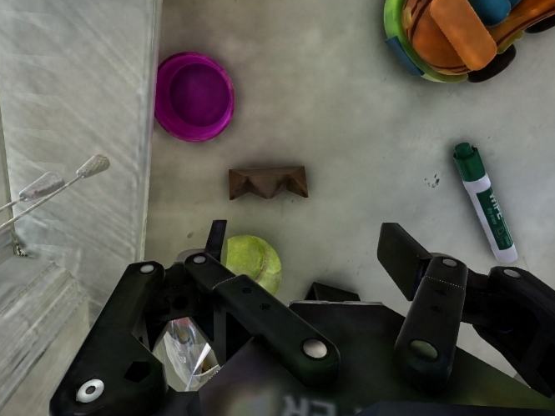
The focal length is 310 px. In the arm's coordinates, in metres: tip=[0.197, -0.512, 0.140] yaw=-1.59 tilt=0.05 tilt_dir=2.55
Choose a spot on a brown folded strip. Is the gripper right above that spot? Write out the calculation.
Brown folded strip: at (295, 179)
Where the gripper would land: (287, 180)
Error right in the picture: about 0.007 m
Error up in the picture: about 0.002 m
Picture right, in the arm's axes = (cos(yaw), sin(yaw)) = (cos(-1.59), sin(-1.59)) = (-0.019, -1.000)
Picture up, in the arm's axes = (-sin(yaw), cos(yaw)) = (1.000, -0.019)
Move = error right * picture right + error up * picture up = 0.007 * (-0.019, -1.000) + 0.002 * (1.000, -0.019) = (0.002, -0.007) m
Target = tip + move = (0.197, -0.512) + (0.002, -0.007) = (0.199, -0.519) m
Length of the move = sqrt(0.002^2 + (-0.007)^2) = 0.007 m
Lined up (within 0.02 m)? 0.007 < 0.02, so yes
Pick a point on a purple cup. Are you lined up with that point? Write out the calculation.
Purple cup: at (185, 85)
Where the gripper would land: (287, 180)
Error right in the picture: about -0.080 m
Error up in the picture: about 0.069 m
Picture right, in the arm's axes = (cos(yaw), sin(yaw)) = (cos(-1.59), sin(-1.59)) = (-0.019, -1.000)
Picture up, in the arm's axes = (-sin(yaw), cos(yaw)) = (1.000, -0.019)
Move = error right * picture right + error up * picture up = -0.080 * (-0.019, -1.000) + 0.069 * (1.000, -0.019) = (0.071, 0.079) m
Target = tip + move = (0.197, -0.512) + (0.071, 0.079) = (0.268, -0.433) m
Length of the move = sqrt(0.071^2 + 0.079^2) = 0.106 m
Lined up (within 0.02 m)? 0.106 >= 0.02, so no
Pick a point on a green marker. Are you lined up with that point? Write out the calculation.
Green marker: at (481, 197)
Where the gripper would land: (287, 180)
Error right in the picture: about 0.157 m
Error up in the picture: about -0.011 m
Picture right, in the arm's axes = (cos(yaw), sin(yaw)) = (cos(-1.59), sin(-1.59)) = (-0.019, -1.000)
Picture up, in the arm's axes = (-sin(yaw), cos(yaw)) = (1.000, -0.019)
Move = error right * picture right + error up * picture up = 0.157 * (-0.019, -1.000) + (-0.011) * (1.000, -0.019) = (-0.014, -0.157) m
Target = tip + move = (0.197, -0.512) + (-0.014, -0.157) = (0.183, -0.669) m
Length of the move = sqrt((-0.014)^2 + (-0.157)^2) = 0.158 m
Lined up (within 0.02 m)? 0.158 >= 0.02, so no
